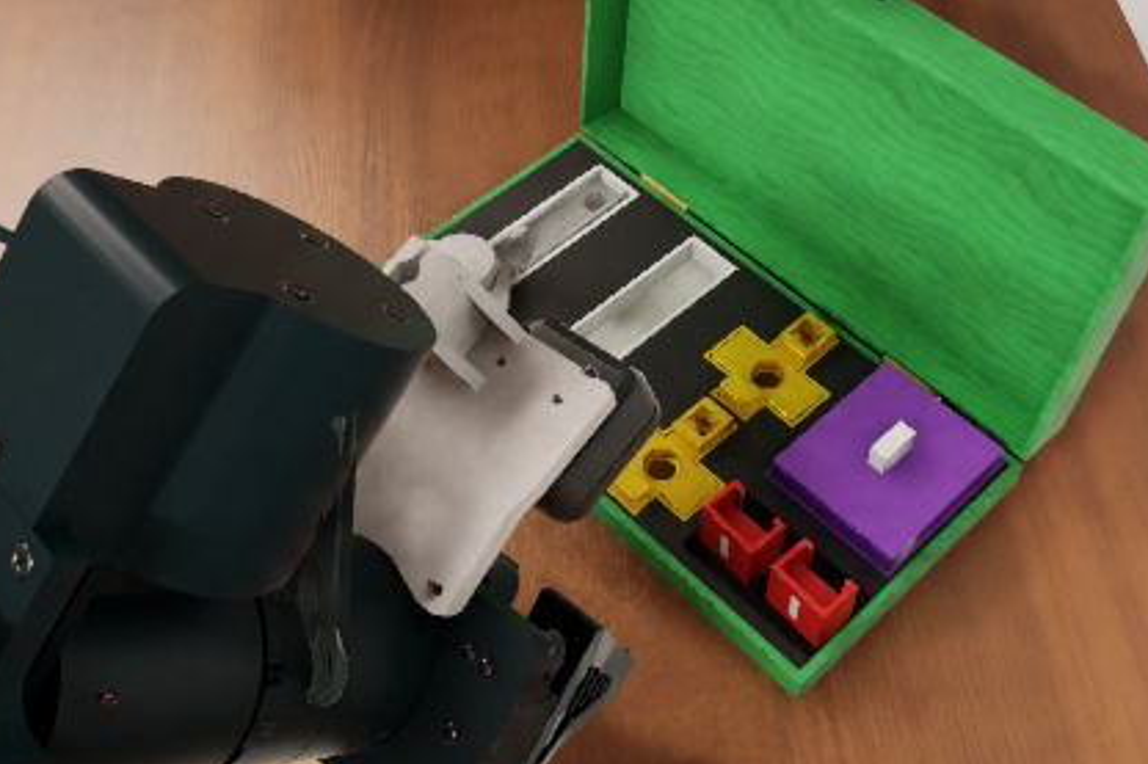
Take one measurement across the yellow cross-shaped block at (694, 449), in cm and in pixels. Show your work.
Physical size ≈ 4.6 cm
Edge pixels: (657, 496), (725, 412)
Size in pixels = sqrt((725 - 657)^2 + (496 - 412)^2) = 108 px
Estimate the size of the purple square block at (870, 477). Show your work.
Physical size ≈ 7.1 cm
Edge pixels: (825, 523), (943, 405)
Size in pixels = sqrt((943 - 825)^2 + (523 - 405)^2) = 167 px
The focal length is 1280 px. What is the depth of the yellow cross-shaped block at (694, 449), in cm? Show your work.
Depth = focal length * physical size / size in pixels = 1280 * 4.6 / 108 = 54.5 cm
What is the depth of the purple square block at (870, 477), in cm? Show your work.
Depth = focal length * physical size / size in pixels = 1280 * 7.1 / 167 = 54.4 cm
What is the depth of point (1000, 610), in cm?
50.6
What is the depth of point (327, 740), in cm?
29.7
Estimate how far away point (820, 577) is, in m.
0.504
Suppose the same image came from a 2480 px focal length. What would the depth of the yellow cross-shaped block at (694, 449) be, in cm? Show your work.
Depth = focal length * physical size / size in pixels = 2480 * 4.6 / 108 = 105.6 cm
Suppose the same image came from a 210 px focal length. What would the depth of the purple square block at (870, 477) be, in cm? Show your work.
Depth = focal length * physical size / size in pixels = 210 * 7.1 / 167 = 8.9 cm
